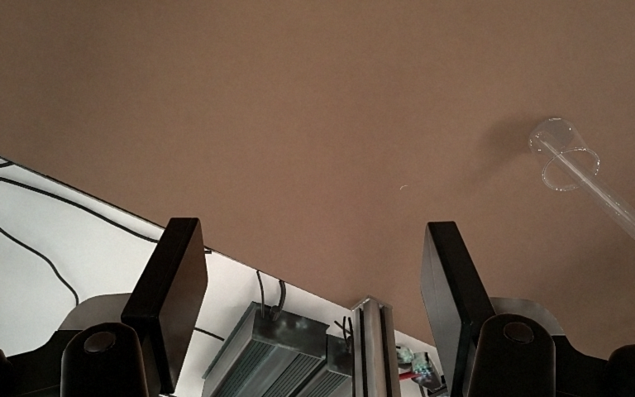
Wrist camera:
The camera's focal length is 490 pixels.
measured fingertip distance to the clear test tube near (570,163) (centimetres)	40
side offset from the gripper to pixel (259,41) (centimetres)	5 to the left
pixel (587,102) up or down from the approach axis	down
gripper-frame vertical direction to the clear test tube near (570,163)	down
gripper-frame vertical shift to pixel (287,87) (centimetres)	4 down
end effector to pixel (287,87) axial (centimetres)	35
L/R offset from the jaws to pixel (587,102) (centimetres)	26 to the right
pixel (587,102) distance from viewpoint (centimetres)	47
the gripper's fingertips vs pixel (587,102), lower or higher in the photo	lower
